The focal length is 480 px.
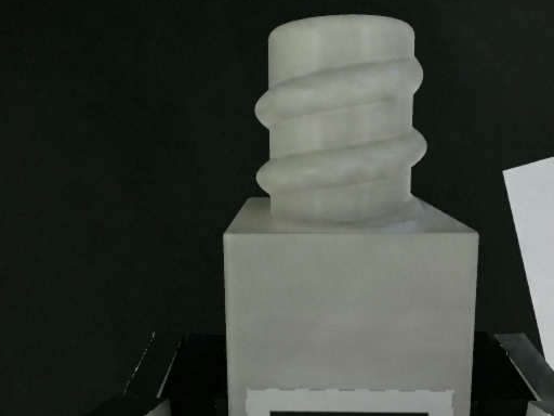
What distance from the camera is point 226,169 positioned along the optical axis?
0.463 ft

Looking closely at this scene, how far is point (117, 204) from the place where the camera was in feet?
0.47

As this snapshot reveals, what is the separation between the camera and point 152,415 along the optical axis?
0.06m

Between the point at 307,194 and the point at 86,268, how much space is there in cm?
10.9

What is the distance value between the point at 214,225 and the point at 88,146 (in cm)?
4.4

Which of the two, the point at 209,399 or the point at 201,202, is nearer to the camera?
the point at 209,399

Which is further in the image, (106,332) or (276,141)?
(106,332)

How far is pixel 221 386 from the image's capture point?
65 millimetres

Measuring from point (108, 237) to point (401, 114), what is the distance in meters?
0.11

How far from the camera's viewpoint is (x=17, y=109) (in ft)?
0.46

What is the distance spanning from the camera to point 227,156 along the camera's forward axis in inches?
5.53

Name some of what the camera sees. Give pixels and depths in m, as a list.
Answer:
- white table leg (377,372): 0.058 m

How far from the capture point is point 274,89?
6.2cm

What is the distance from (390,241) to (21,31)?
130mm

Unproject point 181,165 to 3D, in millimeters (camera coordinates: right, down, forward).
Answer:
(-28, -13, 142)

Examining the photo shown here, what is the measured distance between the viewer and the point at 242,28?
0.441 feet

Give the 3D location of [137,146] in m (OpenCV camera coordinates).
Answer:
(-0.041, -0.018, 0.141)

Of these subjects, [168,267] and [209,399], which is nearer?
[209,399]
